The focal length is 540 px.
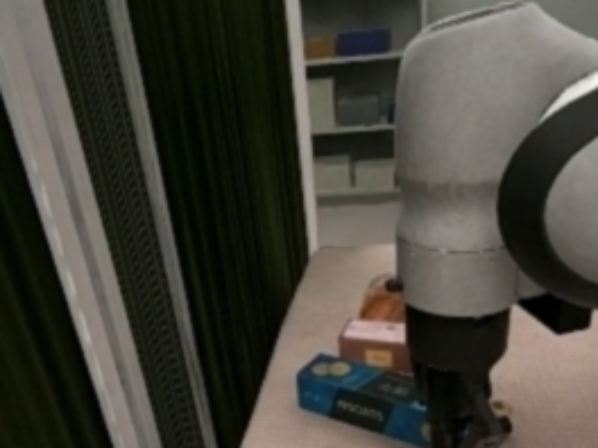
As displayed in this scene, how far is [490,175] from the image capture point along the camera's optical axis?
311 mm

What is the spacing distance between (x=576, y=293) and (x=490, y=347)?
0.139 m

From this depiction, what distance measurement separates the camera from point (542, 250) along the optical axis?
8.86 inches

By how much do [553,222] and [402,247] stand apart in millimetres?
146

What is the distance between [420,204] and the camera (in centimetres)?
33.8

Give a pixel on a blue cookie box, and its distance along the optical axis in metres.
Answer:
(374, 399), 0.542 metres

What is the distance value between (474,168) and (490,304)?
0.090 m

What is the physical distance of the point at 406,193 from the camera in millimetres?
348

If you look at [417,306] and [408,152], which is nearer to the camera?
[408,152]

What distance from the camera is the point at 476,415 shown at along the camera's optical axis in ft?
1.181

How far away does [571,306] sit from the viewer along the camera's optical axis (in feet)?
1.137

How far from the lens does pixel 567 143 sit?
8.46 inches

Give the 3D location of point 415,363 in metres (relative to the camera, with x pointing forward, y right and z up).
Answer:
(0.451, 0.121, -0.126)

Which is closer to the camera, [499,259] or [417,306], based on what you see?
[499,259]

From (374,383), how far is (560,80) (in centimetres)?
36.8

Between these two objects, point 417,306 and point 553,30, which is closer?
point 553,30

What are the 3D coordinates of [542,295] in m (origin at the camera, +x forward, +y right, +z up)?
(0.365, 0.186, -0.054)

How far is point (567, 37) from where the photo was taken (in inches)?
11.70
